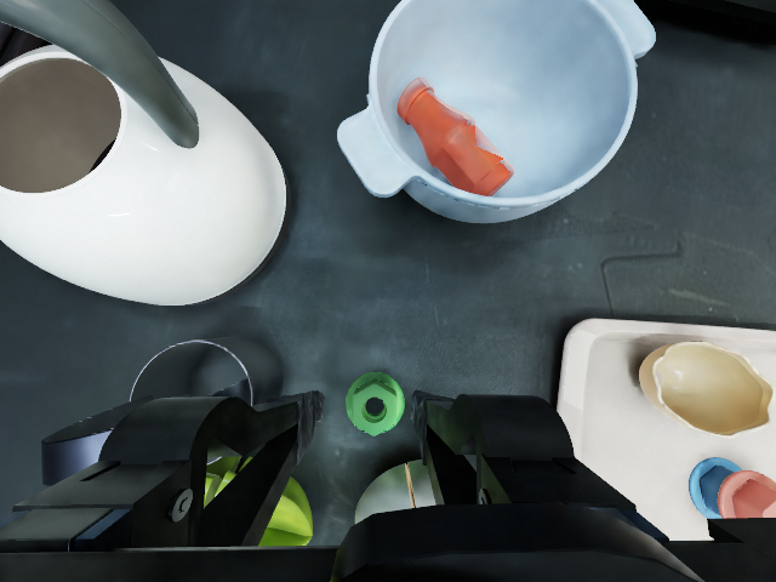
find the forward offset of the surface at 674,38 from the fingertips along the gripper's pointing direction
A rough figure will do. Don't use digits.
two centimetres
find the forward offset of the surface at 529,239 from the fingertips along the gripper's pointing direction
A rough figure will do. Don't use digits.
two centimetres
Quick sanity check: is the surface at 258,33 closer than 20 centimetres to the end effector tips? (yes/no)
no
